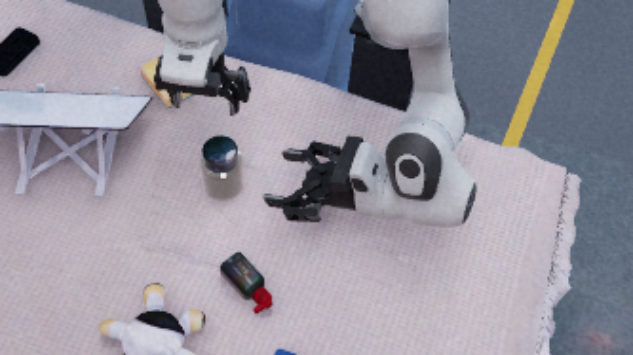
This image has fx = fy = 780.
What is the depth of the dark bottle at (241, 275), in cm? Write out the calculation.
Real size ≈ 7.1 cm
Endpoints: (226, 260), (256, 290)
Apparent size = √((256 − 226)² + (290 − 260)²) = 42 px
Distance from the camera = focal length × real size ÷ apparent size = 780 × 7.1 ÷ 42 = 131.9 cm
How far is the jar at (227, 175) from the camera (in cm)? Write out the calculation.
Real size ≈ 7.1 cm
Endpoints: (201, 178), (243, 174)
Apparent size = √((243 − 201)² + (178 − 174)²) = 42 px
Distance from the camera = focal length × real size ÷ apparent size = 780 × 7.1 ÷ 42 = 131.9 cm
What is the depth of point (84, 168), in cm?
140.6
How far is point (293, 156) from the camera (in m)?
1.334
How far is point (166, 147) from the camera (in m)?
1.443
